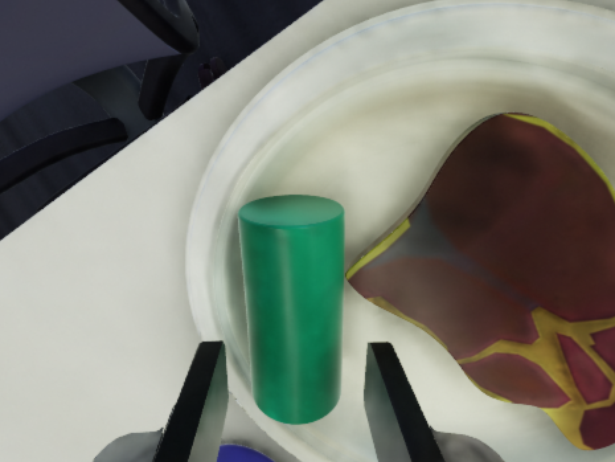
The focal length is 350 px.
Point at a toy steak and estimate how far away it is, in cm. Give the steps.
Position in the image: (533, 315)
Edge pixels: (465, 375), (613, 189)
Span in the image = √((613 - 465)² + (375 - 189)²) = 238 px
Actual span ≈ 6.0 cm
Distance from the camera = focal length × actual span / span in the image = 350 × 6.0 / 238 = 8.8 cm
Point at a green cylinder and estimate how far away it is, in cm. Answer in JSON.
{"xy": [307, 291], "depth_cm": 8.7}
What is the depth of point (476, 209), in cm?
8.8
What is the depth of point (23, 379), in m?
0.180
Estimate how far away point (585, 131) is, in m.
0.082
